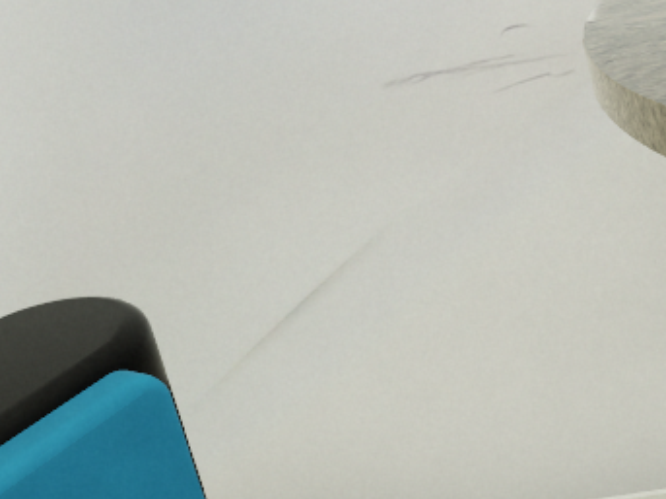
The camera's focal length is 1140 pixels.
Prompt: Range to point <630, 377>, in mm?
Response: About 1256 millimetres

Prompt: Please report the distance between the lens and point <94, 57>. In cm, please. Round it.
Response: About 127 centimetres

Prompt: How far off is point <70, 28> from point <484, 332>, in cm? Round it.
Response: About 54 centimetres

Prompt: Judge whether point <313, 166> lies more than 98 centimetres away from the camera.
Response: Yes

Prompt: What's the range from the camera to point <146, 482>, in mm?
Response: About 85 millimetres

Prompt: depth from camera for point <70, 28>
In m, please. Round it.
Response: About 1.27 metres

